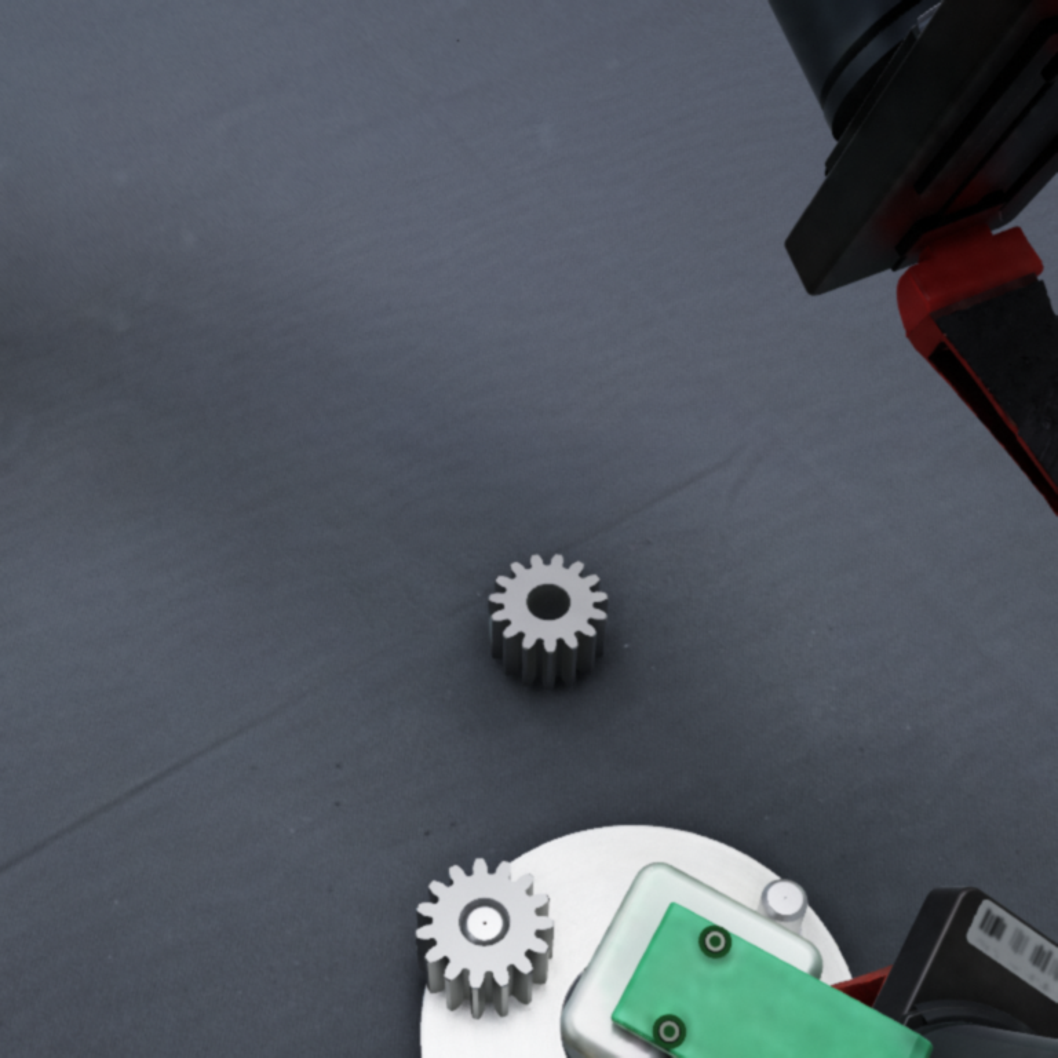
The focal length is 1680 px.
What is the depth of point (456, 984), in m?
0.503
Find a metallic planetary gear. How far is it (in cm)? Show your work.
Pixel: (451, 974)
Edge pixels: (484, 861), (484, 1010)
Size in the image = 1010 − 861 = 149 px
True size ≈ 4.5 cm
Depth = focal length × true size ÷ size in the image = 1680 × 4.5 ÷ 149 = 50.7 cm
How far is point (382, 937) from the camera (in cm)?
54.2
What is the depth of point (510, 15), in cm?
82.9
